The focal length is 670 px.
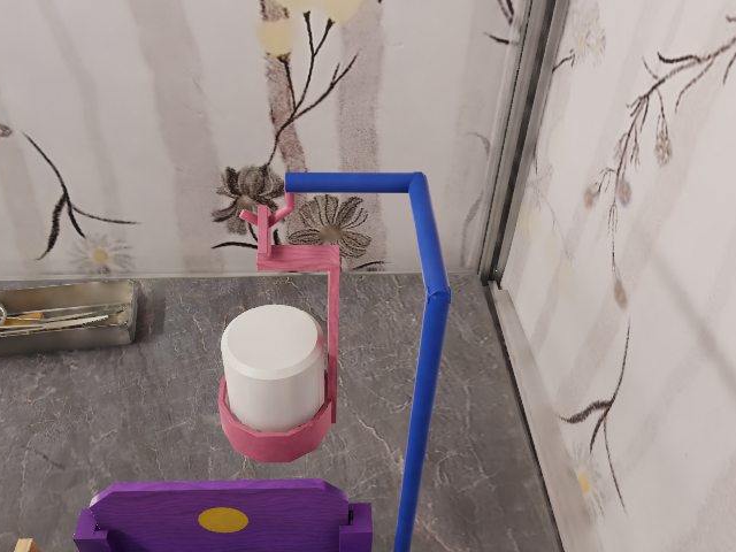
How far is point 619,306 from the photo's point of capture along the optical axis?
0.561 metres

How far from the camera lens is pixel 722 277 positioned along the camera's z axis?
42.6cm

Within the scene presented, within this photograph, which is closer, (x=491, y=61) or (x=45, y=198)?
(x=491, y=61)

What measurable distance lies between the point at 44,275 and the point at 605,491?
0.691 m

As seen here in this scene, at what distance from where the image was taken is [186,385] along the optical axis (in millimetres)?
678

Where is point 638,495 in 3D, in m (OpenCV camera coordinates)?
(0.212, 0.171, 0.529)

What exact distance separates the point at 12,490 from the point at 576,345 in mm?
528

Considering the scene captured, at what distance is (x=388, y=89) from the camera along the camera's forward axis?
28.04 inches

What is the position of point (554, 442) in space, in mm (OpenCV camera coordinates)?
(184, 164, 665)

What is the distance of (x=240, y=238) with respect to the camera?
0.828m

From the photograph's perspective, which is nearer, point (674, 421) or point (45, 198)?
point (674, 421)

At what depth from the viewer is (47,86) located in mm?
687

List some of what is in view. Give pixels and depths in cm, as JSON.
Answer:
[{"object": "metal scissors", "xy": [62, 323], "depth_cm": 71.6}, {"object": "pink holder", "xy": [306, 258], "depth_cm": 37.2}, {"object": "white bottle", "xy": [258, 349], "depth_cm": 40.9}]

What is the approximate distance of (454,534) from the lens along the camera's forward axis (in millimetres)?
570

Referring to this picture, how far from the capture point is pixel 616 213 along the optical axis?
1.840 ft

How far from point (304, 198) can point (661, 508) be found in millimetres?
494

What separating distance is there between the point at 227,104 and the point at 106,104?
126mm
